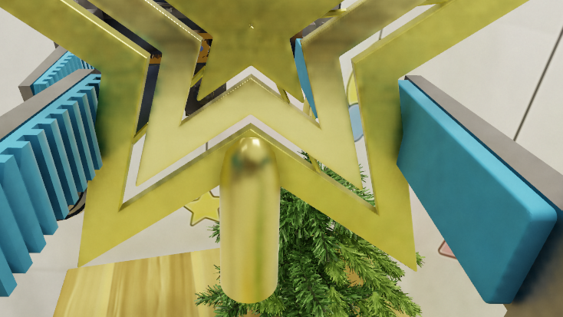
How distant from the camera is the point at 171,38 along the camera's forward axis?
6.5cm

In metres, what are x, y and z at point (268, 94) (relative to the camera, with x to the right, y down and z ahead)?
(-0.003, -0.013, 0.072)

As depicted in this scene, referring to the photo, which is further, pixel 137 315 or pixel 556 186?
pixel 137 315

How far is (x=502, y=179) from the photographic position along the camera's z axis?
0.157 ft

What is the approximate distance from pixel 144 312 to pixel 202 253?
160 mm

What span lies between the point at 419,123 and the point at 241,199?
0.127 feet

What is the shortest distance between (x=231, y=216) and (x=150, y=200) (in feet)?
0.064

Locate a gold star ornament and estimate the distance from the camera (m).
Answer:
[236,26], 0.065 m

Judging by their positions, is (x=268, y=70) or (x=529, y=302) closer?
(x=529, y=302)

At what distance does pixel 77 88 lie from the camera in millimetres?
70

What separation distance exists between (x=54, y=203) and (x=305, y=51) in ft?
0.168

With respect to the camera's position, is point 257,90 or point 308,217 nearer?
point 257,90

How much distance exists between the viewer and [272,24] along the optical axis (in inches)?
2.55

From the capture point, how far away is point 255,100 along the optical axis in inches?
2.84

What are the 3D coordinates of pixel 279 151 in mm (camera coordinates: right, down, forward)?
(-1, -1, 78)

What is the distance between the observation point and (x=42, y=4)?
6.1 cm

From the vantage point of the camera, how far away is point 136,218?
0.085m

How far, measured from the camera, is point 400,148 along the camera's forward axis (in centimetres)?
7.9
